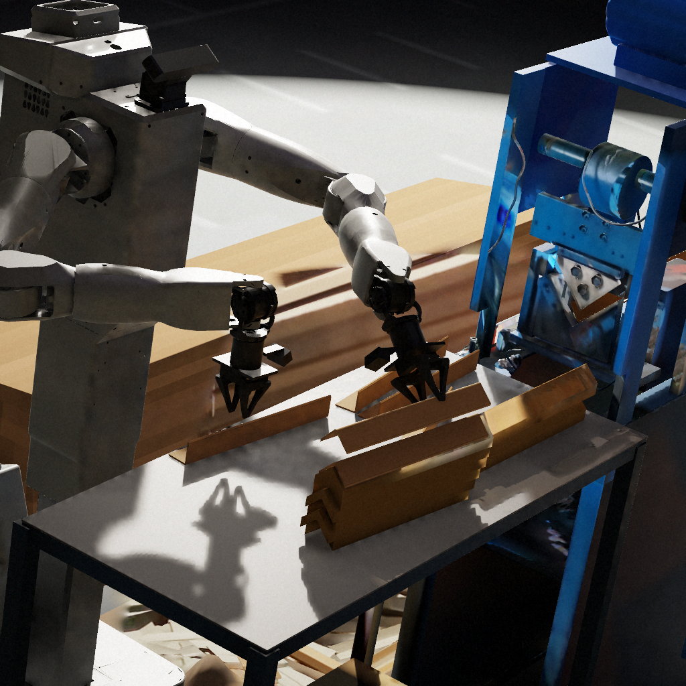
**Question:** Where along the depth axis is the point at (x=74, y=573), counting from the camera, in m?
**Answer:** 4.94

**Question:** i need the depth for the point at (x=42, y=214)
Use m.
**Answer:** 4.30

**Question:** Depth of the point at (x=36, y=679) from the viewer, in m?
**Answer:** 5.07

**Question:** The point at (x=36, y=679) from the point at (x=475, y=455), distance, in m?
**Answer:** 1.36

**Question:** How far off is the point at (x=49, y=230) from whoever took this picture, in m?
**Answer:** 4.68

